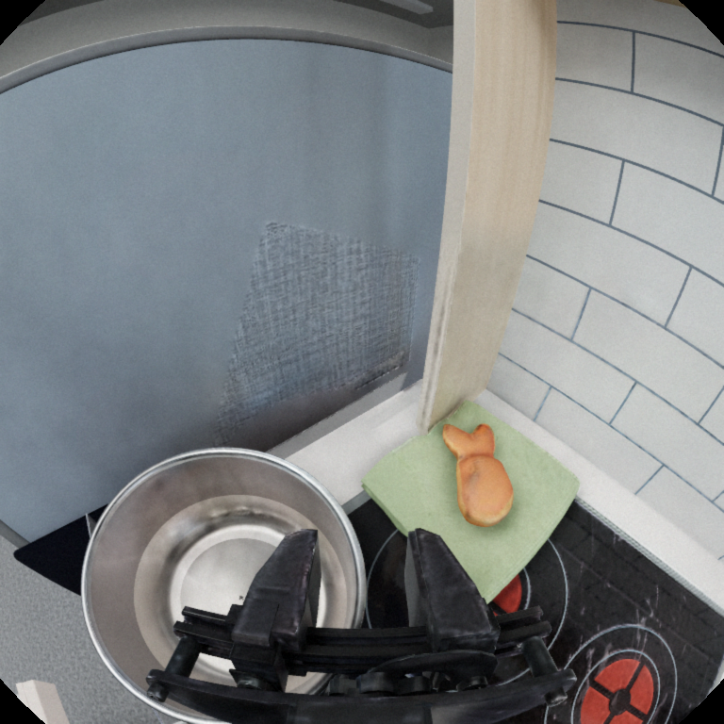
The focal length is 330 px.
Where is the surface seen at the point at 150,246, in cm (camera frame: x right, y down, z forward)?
(-12.0, -6.5, 15.3)

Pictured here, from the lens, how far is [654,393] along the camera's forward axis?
0.14 m

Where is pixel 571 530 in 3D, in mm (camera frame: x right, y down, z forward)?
(122, 98, 149)

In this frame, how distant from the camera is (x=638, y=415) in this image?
15.0 cm

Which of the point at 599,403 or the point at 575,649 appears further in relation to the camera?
the point at 599,403

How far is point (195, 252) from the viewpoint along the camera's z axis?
17.4 cm

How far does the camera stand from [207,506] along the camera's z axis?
0.15 m

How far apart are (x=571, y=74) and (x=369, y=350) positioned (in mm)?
288

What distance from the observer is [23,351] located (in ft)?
0.39

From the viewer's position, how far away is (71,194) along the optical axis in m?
0.11

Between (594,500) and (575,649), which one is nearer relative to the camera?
(575,649)

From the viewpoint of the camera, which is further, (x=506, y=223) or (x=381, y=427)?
(x=381, y=427)

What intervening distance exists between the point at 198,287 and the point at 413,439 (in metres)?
0.16

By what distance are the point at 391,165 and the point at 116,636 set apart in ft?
1.10

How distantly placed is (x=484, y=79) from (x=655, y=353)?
0.524 feet

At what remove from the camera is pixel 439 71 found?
0.20 m

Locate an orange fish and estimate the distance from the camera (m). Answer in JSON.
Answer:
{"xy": [488, 479], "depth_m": 0.148}

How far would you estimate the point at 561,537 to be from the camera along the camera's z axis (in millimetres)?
146
